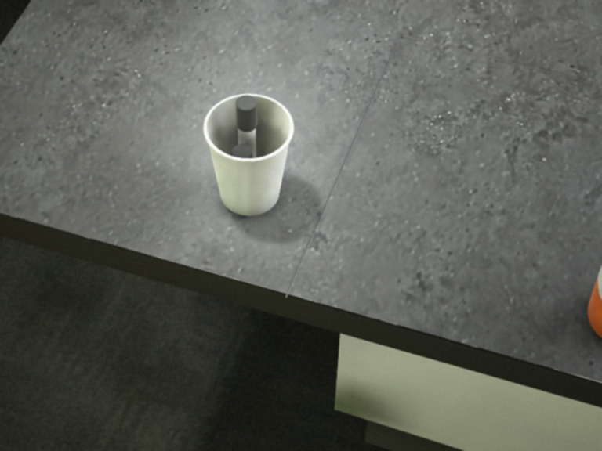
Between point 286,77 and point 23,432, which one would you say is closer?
point 286,77

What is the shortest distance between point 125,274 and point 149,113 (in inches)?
43.54

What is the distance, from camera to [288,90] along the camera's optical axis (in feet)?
4.52

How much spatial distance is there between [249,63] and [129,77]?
122mm

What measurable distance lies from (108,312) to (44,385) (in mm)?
176

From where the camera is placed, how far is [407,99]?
4.504 feet

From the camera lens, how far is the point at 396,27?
1.44m

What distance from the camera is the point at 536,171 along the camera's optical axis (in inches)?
51.91

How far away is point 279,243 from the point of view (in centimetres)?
126.0

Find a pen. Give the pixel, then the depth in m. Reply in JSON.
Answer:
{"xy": [247, 136], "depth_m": 1.242}

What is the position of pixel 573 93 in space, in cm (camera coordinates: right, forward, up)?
(27.3, 138.2, 13.3)

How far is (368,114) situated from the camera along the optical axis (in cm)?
135.9

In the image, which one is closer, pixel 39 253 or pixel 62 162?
pixel 62 162

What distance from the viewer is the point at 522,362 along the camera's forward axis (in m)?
1.19

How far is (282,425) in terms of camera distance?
2251mm

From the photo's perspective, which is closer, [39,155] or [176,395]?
[39,155]

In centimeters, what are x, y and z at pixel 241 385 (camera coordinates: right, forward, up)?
(-10.0, 229.6, -26.7)

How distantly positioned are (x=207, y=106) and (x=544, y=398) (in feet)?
2.61
